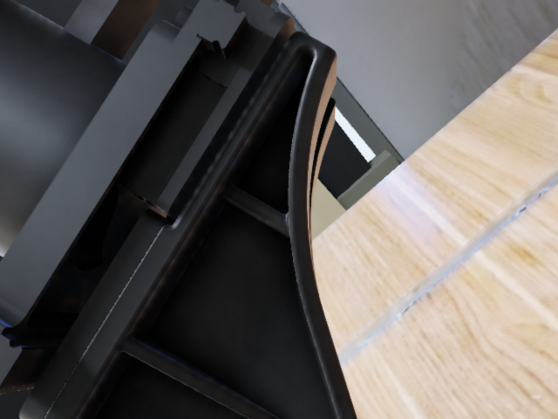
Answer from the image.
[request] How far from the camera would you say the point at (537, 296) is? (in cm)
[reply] ~48.6 cm
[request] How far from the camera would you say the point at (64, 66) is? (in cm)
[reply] ~16.7 cm
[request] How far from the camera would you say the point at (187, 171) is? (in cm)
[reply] ~15.1 cm
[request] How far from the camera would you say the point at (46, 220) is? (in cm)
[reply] ~14.6 cm
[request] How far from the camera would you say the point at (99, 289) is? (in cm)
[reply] ~15.0 cm
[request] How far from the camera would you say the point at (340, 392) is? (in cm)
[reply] ~16.0 cm
